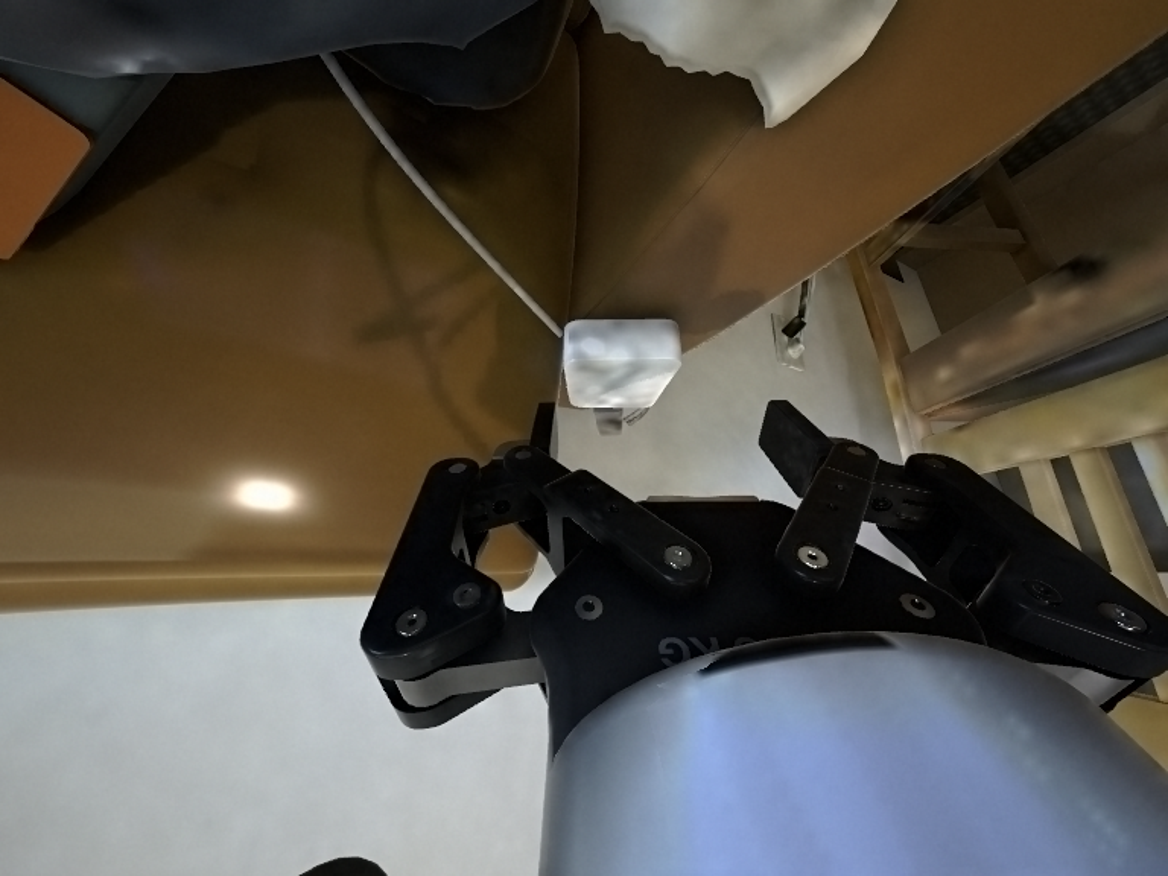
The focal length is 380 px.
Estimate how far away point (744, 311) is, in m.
0.24
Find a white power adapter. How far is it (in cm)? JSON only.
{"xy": [604, 364], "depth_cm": 22.5}
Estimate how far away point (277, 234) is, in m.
0.17
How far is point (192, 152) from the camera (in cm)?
15.5
